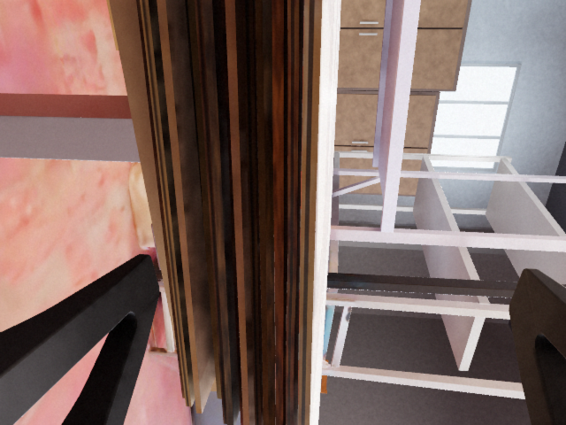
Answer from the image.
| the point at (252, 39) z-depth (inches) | 5.1 |
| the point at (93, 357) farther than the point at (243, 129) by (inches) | 58.3 |
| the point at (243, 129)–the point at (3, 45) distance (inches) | 49.3 |
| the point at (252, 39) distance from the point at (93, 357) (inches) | 67.9 |
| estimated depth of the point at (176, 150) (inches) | 6.1 |
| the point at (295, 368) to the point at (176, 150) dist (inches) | 3.3 |
